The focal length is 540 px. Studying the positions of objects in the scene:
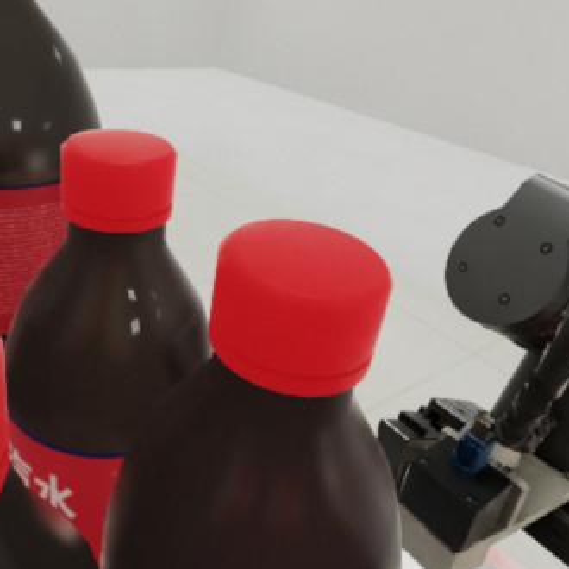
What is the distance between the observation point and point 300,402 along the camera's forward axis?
0.295ft

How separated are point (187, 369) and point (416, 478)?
0.472 ft

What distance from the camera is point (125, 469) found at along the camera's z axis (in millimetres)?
110

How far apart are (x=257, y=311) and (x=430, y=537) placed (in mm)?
204

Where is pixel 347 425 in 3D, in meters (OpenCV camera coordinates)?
(0.009, 0.023, 0.099)

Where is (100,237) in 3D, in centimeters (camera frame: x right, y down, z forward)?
(-4.5, -1.2, 12.3)

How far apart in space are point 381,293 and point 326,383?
0.016 meters

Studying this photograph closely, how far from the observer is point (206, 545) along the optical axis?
0.302ft

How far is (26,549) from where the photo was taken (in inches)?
2.74

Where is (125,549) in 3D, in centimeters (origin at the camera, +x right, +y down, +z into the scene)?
(-3.1, 4.8, 10.2)

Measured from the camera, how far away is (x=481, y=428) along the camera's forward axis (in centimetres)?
24.2

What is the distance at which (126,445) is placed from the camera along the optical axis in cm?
13.5

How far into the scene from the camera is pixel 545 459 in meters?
0.303

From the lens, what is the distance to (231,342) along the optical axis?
0.087 m

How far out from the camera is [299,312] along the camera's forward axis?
0.079m
